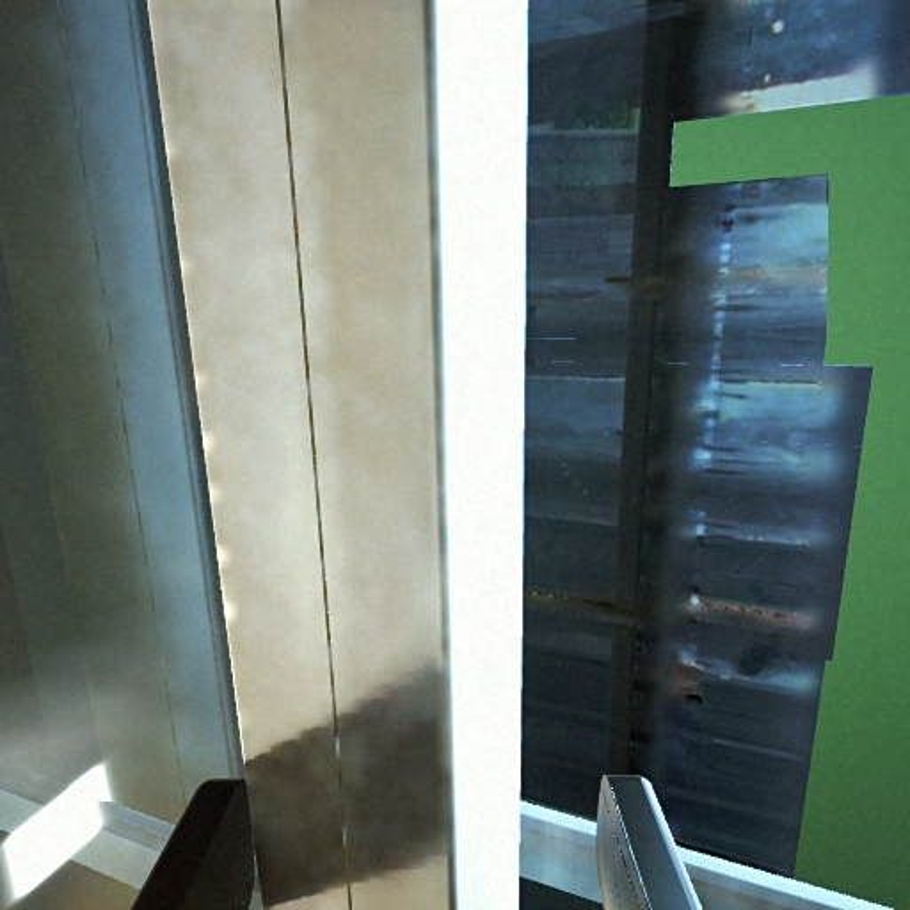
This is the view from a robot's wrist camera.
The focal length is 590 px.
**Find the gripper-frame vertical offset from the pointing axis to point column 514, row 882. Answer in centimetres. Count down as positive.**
2.1

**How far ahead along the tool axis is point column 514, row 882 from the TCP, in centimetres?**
0.6

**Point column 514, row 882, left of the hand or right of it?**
right

